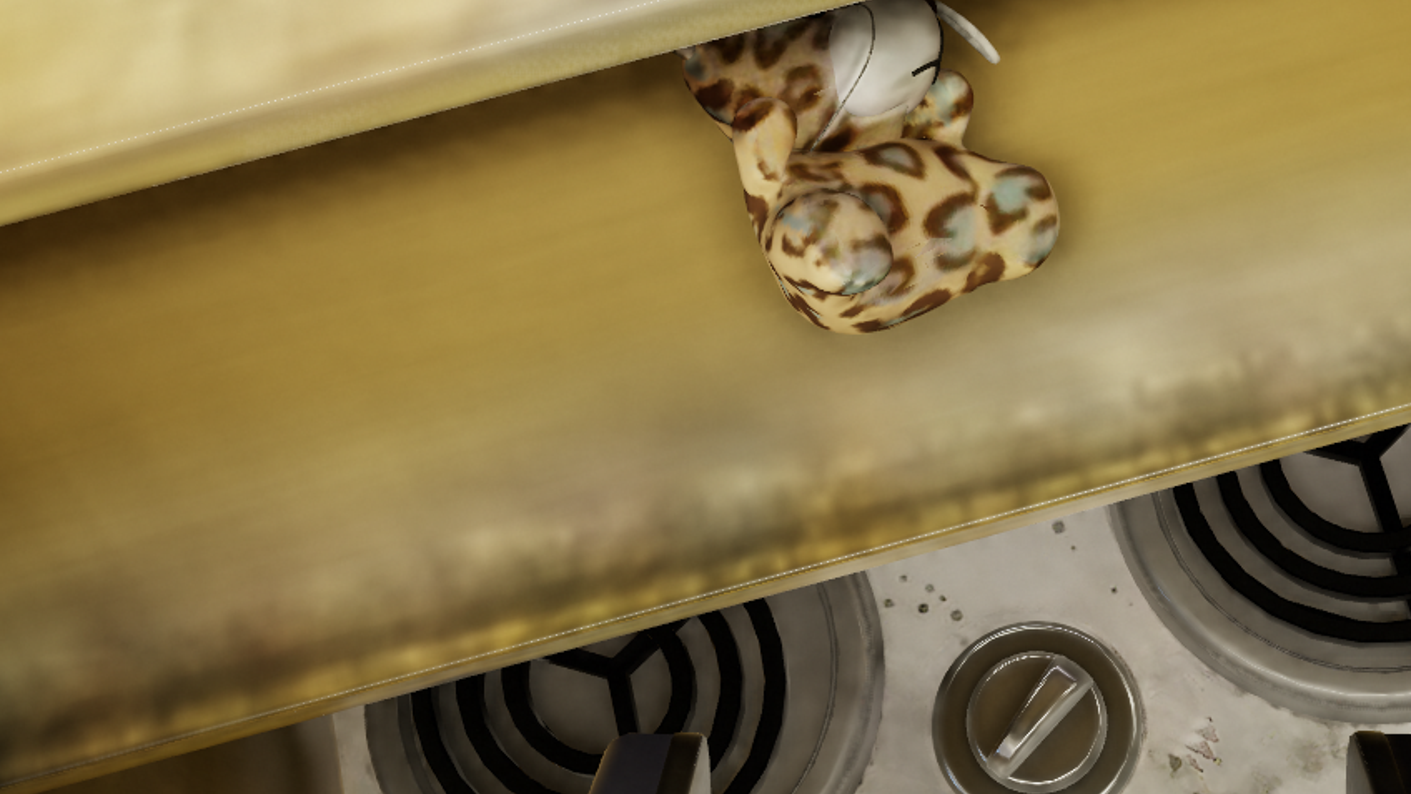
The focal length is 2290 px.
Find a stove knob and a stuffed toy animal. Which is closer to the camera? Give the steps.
Stove knob: pixel (1012, 729), depth ≈ 56.7 cm
Stuffed toy animal: pixel (881, 218), depth ≈ 34.2 cm
Comparison: 34.2 < 56.7
Closer: stuffed toy animal
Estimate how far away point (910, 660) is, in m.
0.60
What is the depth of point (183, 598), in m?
0.36
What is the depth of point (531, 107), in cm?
38.6
